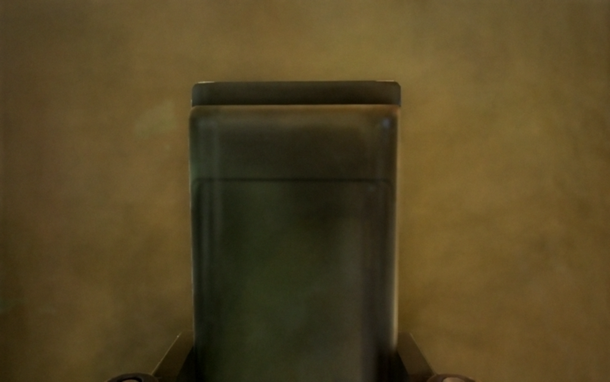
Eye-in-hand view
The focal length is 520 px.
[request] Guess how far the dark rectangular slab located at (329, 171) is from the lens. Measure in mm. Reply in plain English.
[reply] Estimated at 117 millimetres.
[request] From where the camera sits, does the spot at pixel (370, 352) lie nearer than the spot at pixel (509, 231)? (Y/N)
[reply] Y
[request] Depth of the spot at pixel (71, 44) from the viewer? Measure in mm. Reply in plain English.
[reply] Roughly 184 millimetres from the viewpoint.
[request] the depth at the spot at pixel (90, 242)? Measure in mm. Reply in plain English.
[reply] About 183 millimetres from the camera.
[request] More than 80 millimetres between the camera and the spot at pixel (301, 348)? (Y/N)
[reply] Y
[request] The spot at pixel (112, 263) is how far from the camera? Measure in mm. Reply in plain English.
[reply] Somewhere near 183 millimetres.
